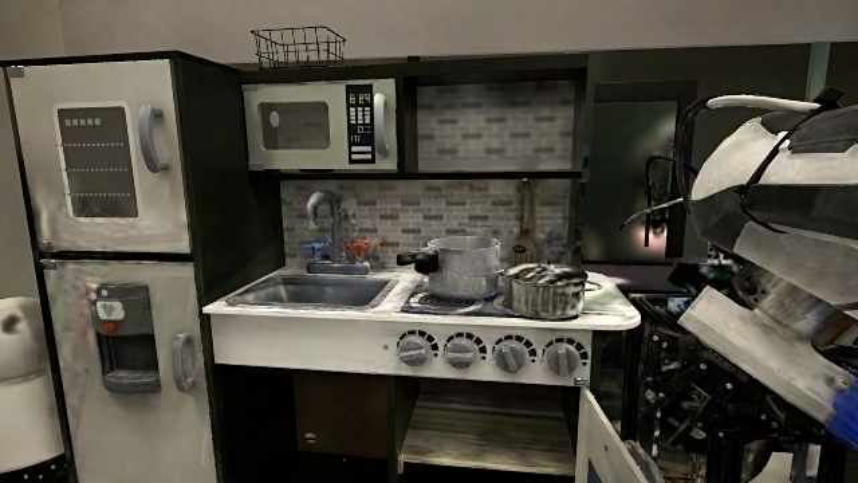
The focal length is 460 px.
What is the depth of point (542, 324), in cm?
63.5
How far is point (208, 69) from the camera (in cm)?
71.7
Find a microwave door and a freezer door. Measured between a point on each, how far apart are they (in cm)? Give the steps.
Microwave door: pixel (313, 114), depth: about 80.0 cm
Freezer door: pixel (109, 153), depth: about 69.8 cm
Gap in the image plane: about 29.7 cm
Depth gap = 80.0 - 69.8 = 10.2 cm
Distance = sqrt(gap in the image plane^2 + depth gap^2) = sqrt(29.7^2 + 10.2^2) = 31.4 cm
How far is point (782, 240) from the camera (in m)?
0.276
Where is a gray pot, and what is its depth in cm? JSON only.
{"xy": [459, 271], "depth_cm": 71.2}
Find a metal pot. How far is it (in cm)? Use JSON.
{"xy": [543, 306], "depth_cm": 62.9}
